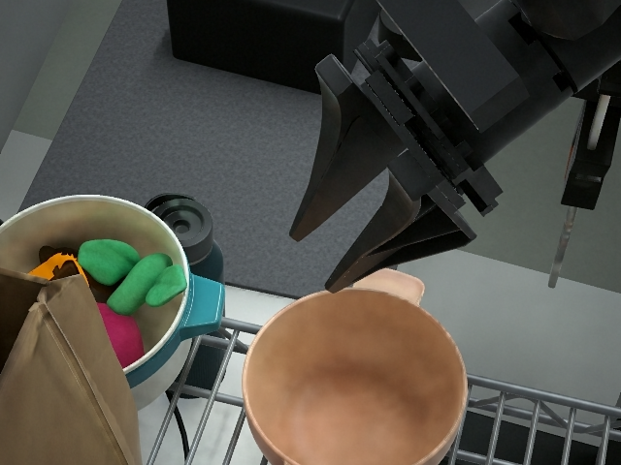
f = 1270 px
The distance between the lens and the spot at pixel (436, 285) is 65.9 in.
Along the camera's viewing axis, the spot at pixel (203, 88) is 74.1 in out.
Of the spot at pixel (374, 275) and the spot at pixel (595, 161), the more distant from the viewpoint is the spot at pixel (595, 161).
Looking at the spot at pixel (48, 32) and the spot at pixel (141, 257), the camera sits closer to the spot at pixel (141, 257).
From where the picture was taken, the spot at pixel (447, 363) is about 27.3 in away.
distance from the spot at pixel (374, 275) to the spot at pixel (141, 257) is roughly 5.7 in
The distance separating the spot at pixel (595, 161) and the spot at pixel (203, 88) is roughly 43.7 in.
